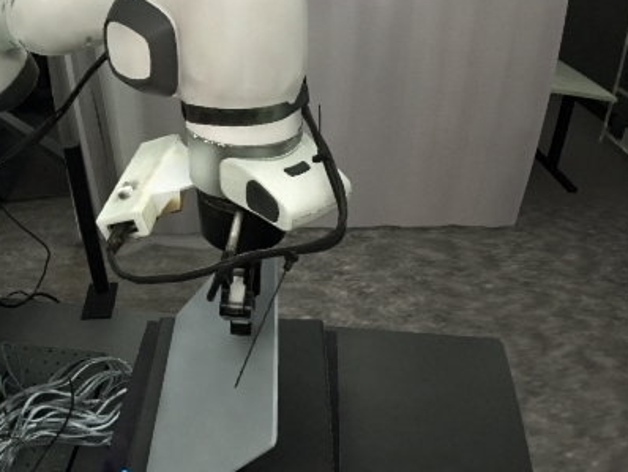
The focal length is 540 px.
depth to the point at (332, 109) (cm): 241
point-to-point distance the point at (13, 359)–the point at (379, 313) (cm): 170
the point at (33, 302) → the point at (505, 378) length (cm): 91
the point at (590, 427) vs the point at (13, 359) farther: point at (590, 427)
3D distance between the point at (332, 109) and the point at (177, 270) (cm): 103
the point at (33, 302) distance to camera (cm): 95
camera range to the point at (505, 378) (cm): 88
